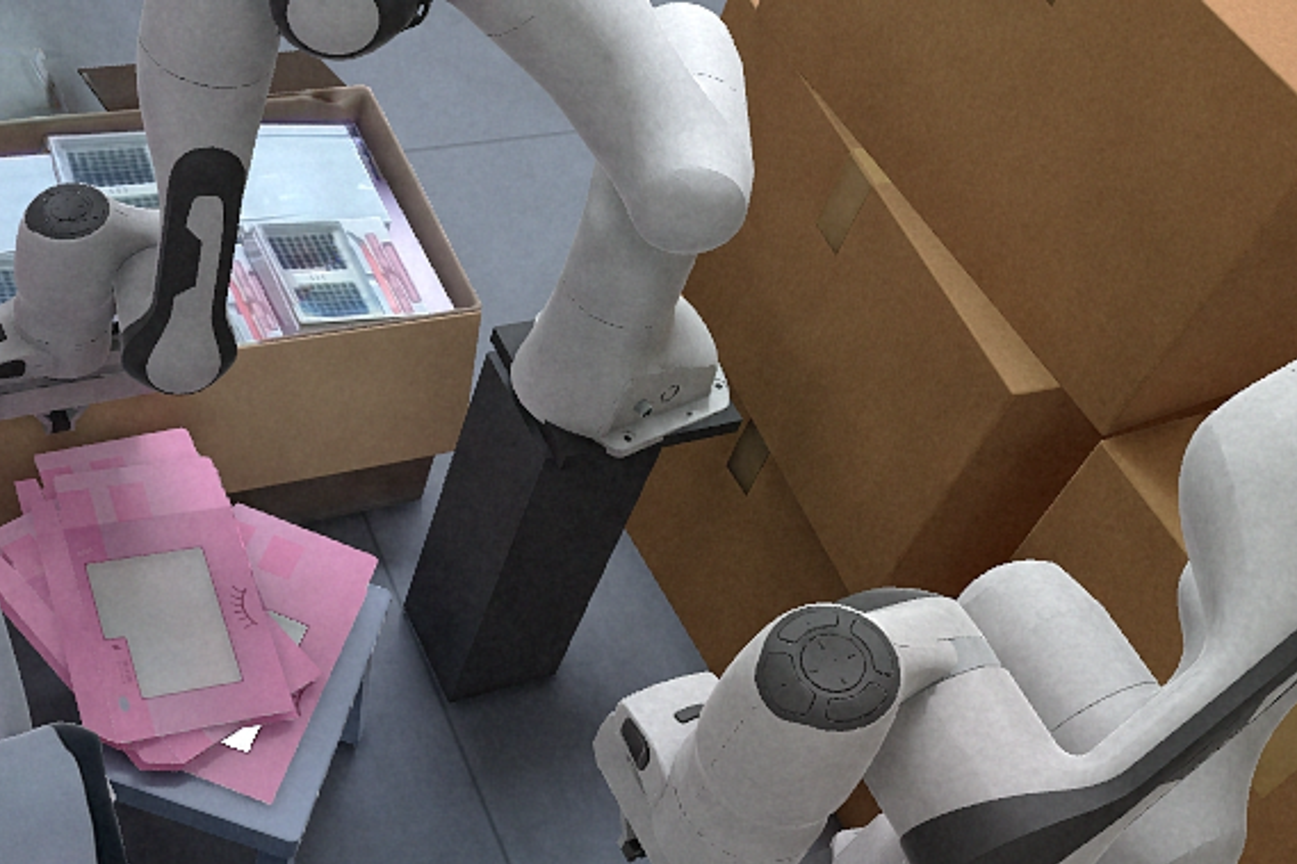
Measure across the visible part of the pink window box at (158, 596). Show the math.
Real size ≈ 18.6 cm
Edges: (57, 621), (250, 574)
Apparent size = √((250 − 57)² + (621 − 574)²) = 199 px
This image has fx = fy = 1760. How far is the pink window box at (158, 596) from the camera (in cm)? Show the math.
Depth = focal length × real size ÷ apparent size = 1760 × 18.6 ÷ 199 = 164.5 cm
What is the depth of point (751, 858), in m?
0.93
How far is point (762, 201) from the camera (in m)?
1.85
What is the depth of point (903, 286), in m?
1.65
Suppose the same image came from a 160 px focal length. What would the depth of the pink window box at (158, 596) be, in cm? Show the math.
Depth = focal length × real size ÷ apparent size = 160 × 18.6 ÷ 199 = 15.0 cm
